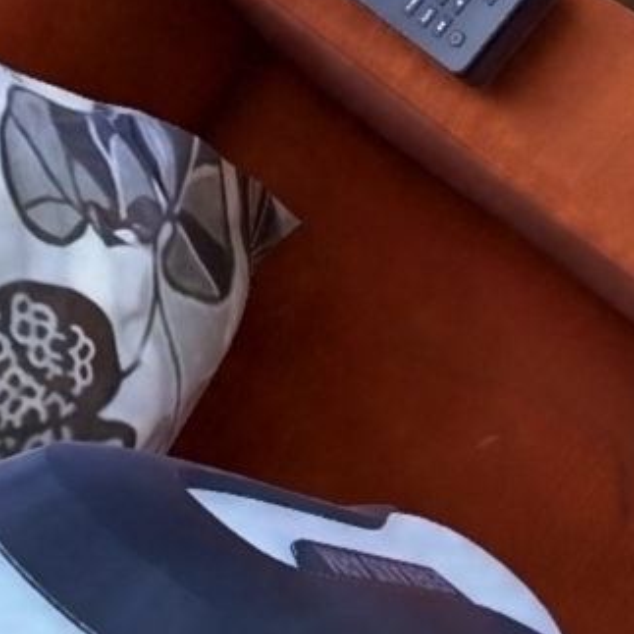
- Tell me the distance between the camera and the point at (364, 277).
A. 718.8 centimetres B. 67.6 centimetres C. 148.7 centimetres D. 326.9 centimetres
- B. 67.6 centimetres
- How far does the camera sit from the point at (542, 419)?
A. 37.7 centimetres B. 63.0 centimetres
- B. 63.0 centimetres
- Is the distance from the camera to the point at (421, 629) greater than the distance to the point at (587, 93)?
A. No B. Yes
- A. No
- Of the two, the point at (199, 528) and the point at (556, 234), which is closest to the camera?
A. the point at (556, 234) B. the point at (199, 528)
- B. the point at (199, 528)
- Please give distance of the point at (199, 528) from the point at (556, 234).
A. 22.7 centimetres B. 34.2 centimetres C. 51.6 centimetres
- B. 34.2 centimetres
- How far from the camera would you say the point at (144, 42) is?
A. 20.4 centimetres B. 36.9 centimetres C. 121.1 centimetres D. 66.8 centimetres
- D. 66.8 centimetres
